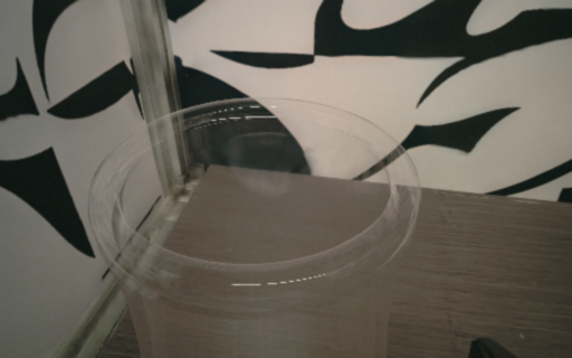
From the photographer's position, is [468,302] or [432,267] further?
[432,267]

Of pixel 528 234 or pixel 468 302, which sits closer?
pixel 468 302

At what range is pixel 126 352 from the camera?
0.262m

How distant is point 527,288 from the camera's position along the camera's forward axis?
1.005 feet

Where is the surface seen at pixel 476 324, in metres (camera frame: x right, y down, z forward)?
(0.131, 0.100, 0.280)

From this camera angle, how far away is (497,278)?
1.031 ft

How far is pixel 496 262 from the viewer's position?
1.076 feet

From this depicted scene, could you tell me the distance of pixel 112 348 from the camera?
0.869 ft

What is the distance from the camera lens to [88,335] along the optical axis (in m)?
0.332

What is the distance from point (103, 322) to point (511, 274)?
0.310m

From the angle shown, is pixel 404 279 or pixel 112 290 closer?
pixel 404 279

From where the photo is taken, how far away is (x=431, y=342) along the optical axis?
268 millimetres

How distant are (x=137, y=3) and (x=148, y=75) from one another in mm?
66

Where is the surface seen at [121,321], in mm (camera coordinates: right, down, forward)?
(-114, 98, 281)

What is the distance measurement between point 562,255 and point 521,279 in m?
0.053

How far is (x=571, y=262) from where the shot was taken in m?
0.328

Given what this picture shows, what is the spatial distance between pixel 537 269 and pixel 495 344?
27.6 centimetres
